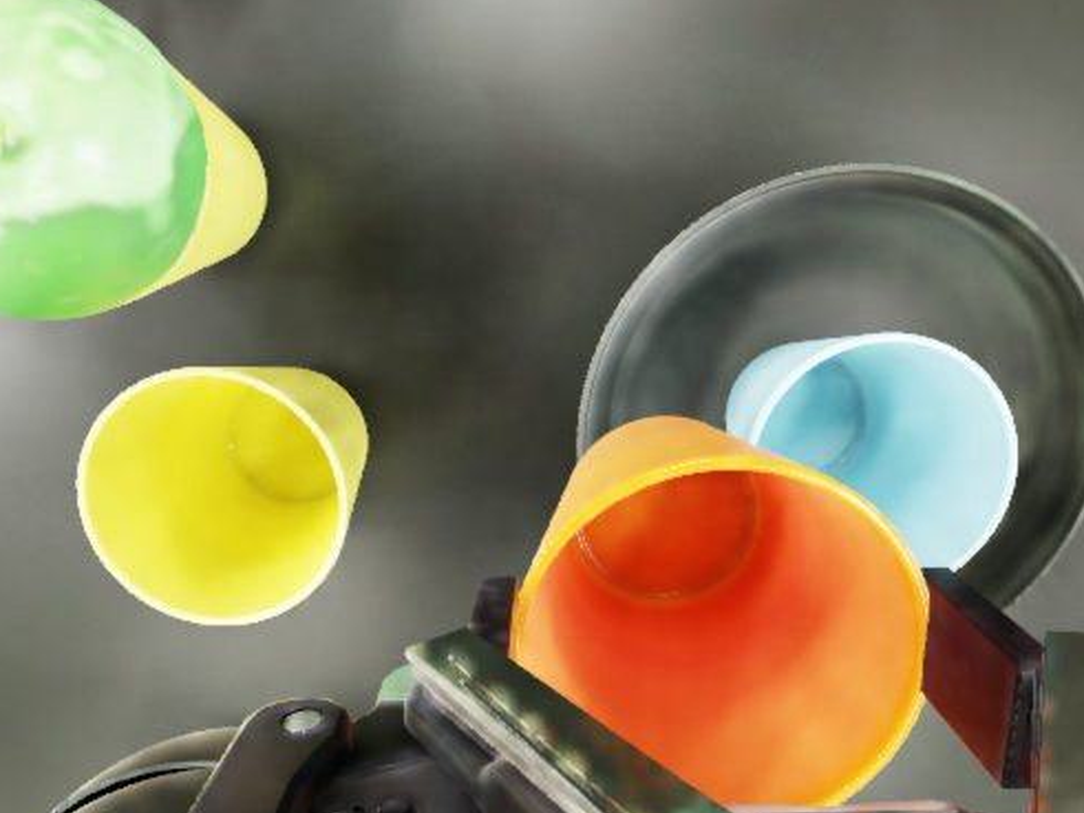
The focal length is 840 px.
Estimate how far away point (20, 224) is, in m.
0.185
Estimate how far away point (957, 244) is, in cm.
28.2
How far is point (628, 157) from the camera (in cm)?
30.2
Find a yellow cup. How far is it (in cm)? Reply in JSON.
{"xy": [164, 491], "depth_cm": 27.9}
